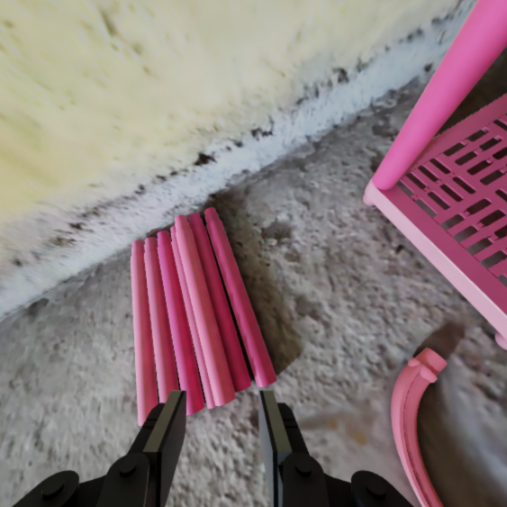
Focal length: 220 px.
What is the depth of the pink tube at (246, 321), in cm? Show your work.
True size ≈ 24.2 cm
Edge pixels: (209, 208), (268, 385)
Size in pixels = √((268 − 209)² + (385 − 208)²) = 187 px
Depth = focal length × true size ÷ size in pixels = 220 × 24.2 ÷ 187 = 28.5 cm
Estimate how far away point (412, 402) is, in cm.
22.1
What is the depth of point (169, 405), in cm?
9.8
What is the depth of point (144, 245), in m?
0.364
